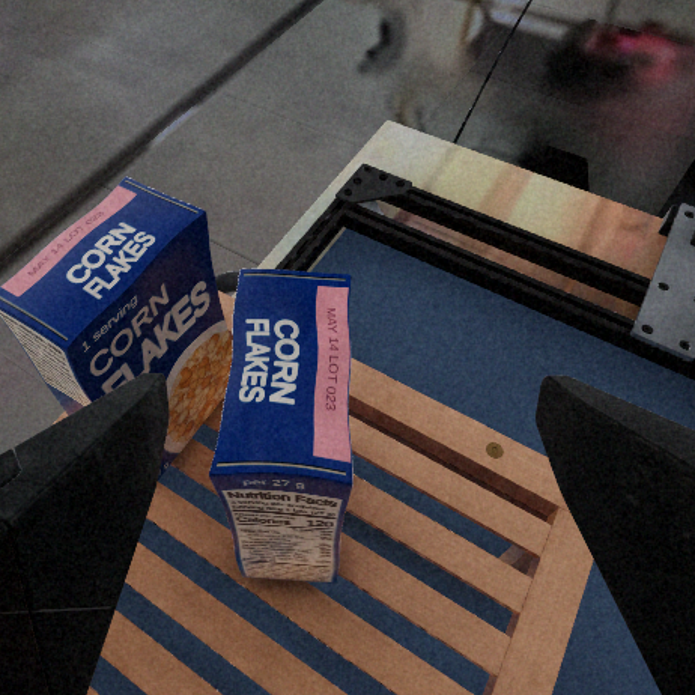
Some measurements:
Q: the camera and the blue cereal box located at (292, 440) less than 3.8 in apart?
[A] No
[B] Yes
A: [A] No
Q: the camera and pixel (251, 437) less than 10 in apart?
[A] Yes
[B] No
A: [A] Yes
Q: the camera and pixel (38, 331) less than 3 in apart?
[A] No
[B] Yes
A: [A] No
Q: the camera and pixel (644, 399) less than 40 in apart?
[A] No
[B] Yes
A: [B] Yes
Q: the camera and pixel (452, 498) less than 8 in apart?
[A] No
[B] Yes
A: [A] No
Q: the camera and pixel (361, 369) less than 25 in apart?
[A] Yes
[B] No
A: [A] Yes
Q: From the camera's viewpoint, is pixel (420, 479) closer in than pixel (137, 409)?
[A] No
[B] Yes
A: [A] No
